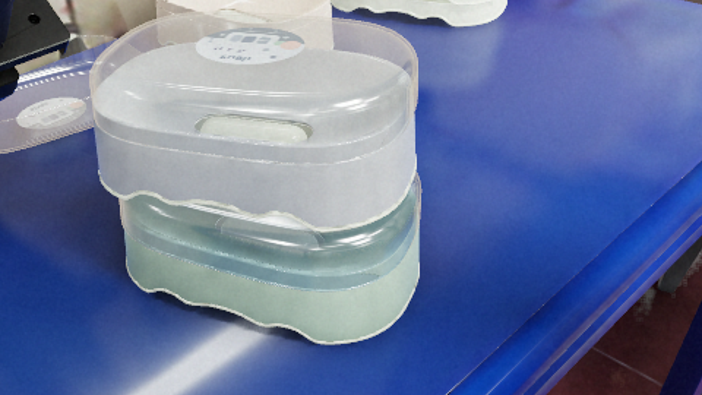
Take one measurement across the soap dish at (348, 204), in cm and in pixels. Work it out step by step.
Actual size ≈ 12.8 cm
Edge pixels: (99, 173), (413, 170)
Size in pixels = √((413 − 99)² + (173 − 170)²) = 314 px
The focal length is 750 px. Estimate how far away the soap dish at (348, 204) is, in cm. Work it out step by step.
Distance from the camera = focal length × actual size / size in pixels = 750 × 12.8 / 314 = 30.6 cm
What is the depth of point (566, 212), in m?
0.372
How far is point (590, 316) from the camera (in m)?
0.325
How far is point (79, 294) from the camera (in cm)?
34.3
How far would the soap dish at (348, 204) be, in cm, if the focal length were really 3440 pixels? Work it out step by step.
Distance from the camera = focal length × actual size / size in pixels = 3440 × 12.8 / 314 = 140.2 cm
